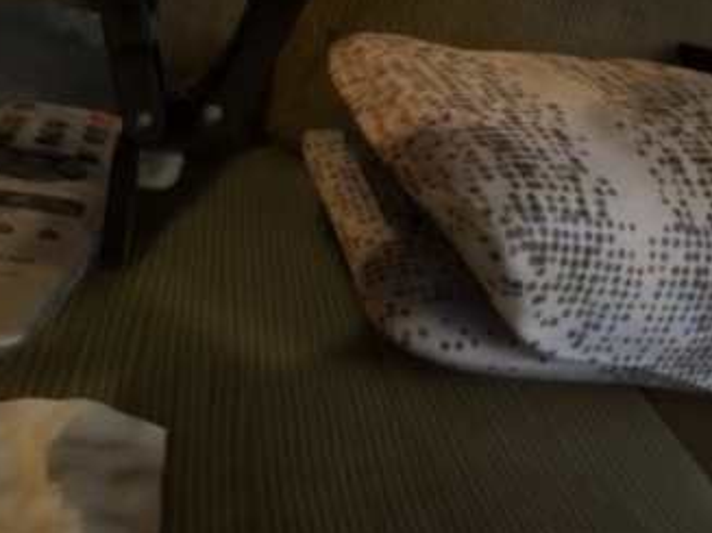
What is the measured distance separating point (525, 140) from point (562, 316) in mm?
89

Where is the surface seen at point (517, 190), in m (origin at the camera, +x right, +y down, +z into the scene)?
(0.074, -0.035, 0.391)

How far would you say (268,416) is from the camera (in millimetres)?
406

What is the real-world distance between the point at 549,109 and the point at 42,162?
29.2 centimetres

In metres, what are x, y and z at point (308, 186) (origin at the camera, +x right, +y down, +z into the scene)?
(-0.039, -0.066, 0.688)

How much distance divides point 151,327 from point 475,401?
7.06 inches

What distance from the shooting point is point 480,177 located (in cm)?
39.4

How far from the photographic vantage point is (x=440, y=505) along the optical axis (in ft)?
1.23

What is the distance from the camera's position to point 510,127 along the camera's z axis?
433 millimetres

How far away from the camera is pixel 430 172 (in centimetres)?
40.4

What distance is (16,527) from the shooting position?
30.2cm

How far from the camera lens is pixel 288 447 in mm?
390

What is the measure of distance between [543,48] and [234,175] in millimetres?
262

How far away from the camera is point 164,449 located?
0.37m

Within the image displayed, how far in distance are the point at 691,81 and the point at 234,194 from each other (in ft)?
1.07

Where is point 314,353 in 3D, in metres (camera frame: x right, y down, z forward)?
(-0.022, 0.047, 0.464)

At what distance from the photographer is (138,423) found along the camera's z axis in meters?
0.37

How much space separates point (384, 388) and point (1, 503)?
0.20 m
